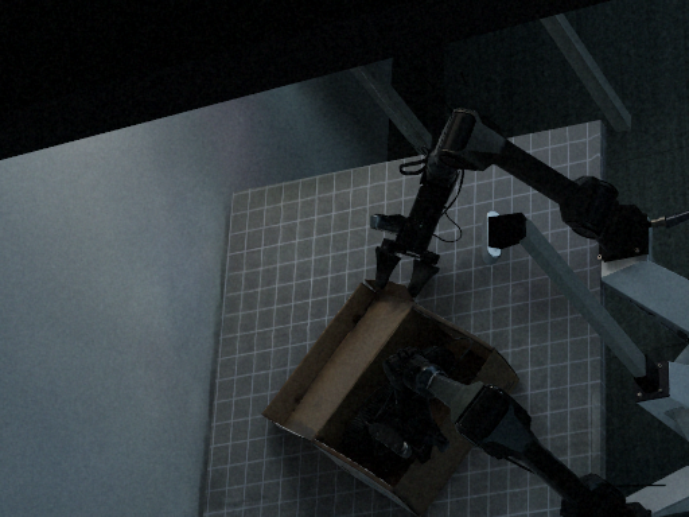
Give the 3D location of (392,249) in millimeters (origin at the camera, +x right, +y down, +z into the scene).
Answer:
(89, -16, 4443)

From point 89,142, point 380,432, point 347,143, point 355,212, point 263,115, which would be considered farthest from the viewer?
point 347,143

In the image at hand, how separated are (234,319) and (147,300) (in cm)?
25.5

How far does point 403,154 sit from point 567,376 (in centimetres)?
150.5

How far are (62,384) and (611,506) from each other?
98.8cm

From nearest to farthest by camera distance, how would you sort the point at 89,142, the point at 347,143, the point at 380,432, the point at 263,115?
the point at 380,432 → the point at 89,142 → the point at 263,115 → the point at 347,143

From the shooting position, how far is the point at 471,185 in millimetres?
4635

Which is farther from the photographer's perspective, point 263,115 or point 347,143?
point 347,143

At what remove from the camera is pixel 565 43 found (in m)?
5.190

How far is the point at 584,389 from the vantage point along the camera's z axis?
429.9 cm

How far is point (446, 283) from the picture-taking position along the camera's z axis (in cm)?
454.9

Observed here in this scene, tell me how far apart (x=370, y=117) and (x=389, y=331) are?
4.538 feet

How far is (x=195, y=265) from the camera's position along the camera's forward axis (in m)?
4.746

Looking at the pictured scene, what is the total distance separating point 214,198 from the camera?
487.4 centimetres

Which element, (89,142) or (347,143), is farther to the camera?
(347,143)

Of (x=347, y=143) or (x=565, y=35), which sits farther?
(x=347, y=143)

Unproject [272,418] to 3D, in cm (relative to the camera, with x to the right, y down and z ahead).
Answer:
(-13.8, 30.5, 454.7)

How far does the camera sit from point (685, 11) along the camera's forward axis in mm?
5564

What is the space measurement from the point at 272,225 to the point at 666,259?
971 millimetres

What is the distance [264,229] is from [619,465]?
0.932 metres

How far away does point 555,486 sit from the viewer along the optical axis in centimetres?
393.2

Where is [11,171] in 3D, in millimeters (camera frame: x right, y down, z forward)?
(-584, -152, 4173)

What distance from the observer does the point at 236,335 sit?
4.714m
